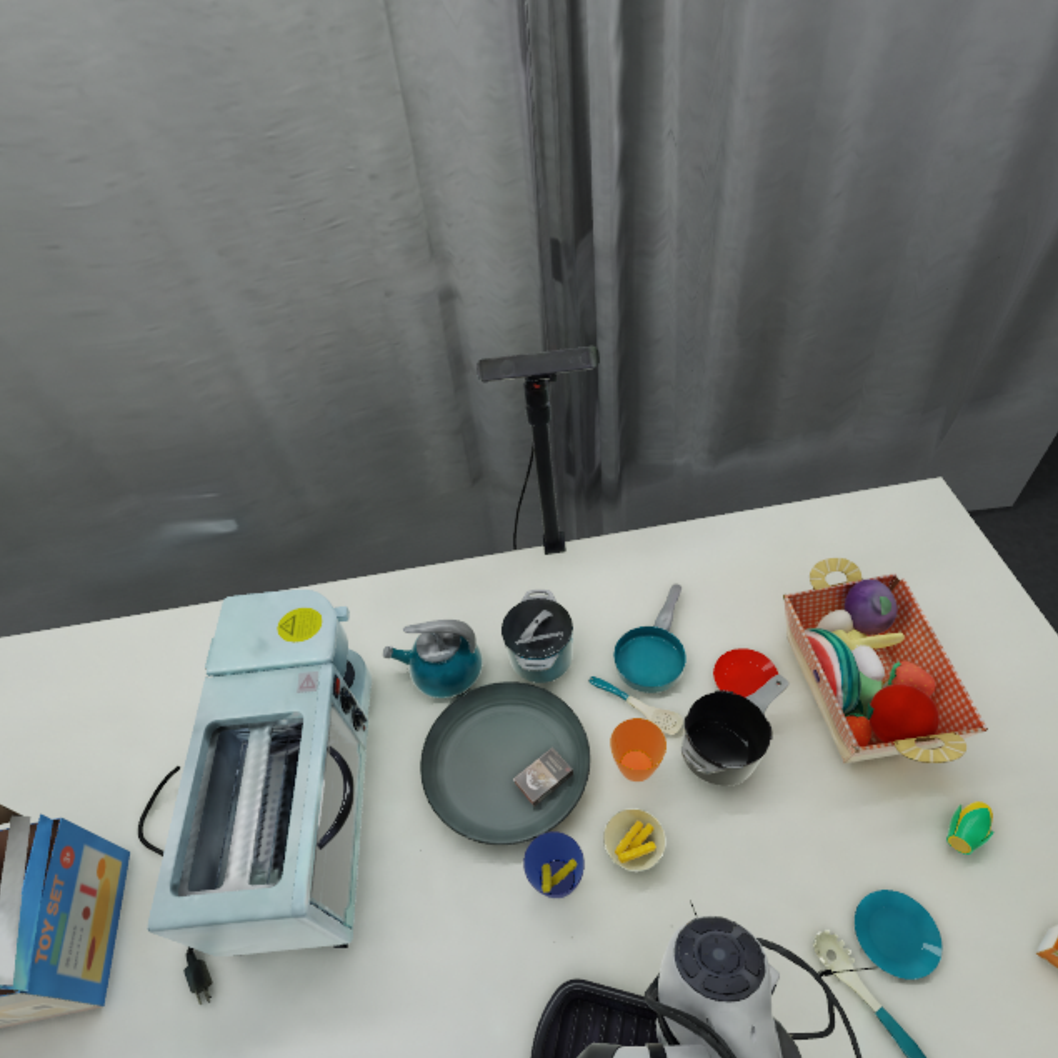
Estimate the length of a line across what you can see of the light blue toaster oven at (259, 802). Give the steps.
Physical size ≈ 47.3 cm
Edge pixels: (248, 954), (276, 591)
Size in the image = sqrt((276 - 248)^2 + (954 - 591)^2) = 364 px
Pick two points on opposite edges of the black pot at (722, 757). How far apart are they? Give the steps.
Physical size ≈ 11.9 cm
Edge pixels: (688, 712), (772, 737)
Size in the image = sqrt((772 - 688)^2 + (737 - 712)^2) = 88 px
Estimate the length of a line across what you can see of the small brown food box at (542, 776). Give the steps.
Physical size ≈ 7.6 cm
Edge pixels: (523, 793), (563, 759)
Size in the image = sqrt((563 - 523)^2 + (793 - 759)^2) = 52 px
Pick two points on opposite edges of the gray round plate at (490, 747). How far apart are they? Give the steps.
Physical size ≈ 25.1 cm
Edge pixels: (420, 763), (589, 763)
Size in the image = 589 - 420 = 169 px
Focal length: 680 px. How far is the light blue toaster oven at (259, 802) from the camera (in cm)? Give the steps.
Depth = focal length * physical size / size in the image = 680 * 47.3 / 364 = 88.4 cm
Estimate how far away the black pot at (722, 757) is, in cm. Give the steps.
Depth = focal length * physical size / size in the image = 680 * 11.9 / 88 = 92.0 cm
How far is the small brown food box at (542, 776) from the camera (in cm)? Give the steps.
Depth = focal length * physical size / size in the image = 680 * 7.6 / 52 = 99.4 cm
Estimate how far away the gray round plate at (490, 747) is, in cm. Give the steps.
Depth = focal length * physical size / size in the image = 680 * 25.1 / 169 = 101.0 cm
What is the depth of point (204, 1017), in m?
0.88
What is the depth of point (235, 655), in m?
0.95
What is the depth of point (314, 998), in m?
0.88
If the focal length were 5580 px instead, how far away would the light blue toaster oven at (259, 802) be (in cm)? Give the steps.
Depth = focal length * physical size / size in the image = 5580 * 47.3 / 364 = 725.1 cm
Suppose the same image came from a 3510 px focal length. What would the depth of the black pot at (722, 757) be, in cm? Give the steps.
Depth = focal length * physical size / size in the image = 3510 * 11.9 / 88 = 474.6 cm
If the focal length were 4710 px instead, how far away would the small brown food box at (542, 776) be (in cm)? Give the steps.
Depth = focal length * physical size / size in the image = 4710 * 7.6 / 52 = 688.4 cm
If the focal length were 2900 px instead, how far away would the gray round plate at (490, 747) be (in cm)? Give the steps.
Depth = focal length * physical size / size in the image = 2900 * 25.1 / 169 = 430.7 cm
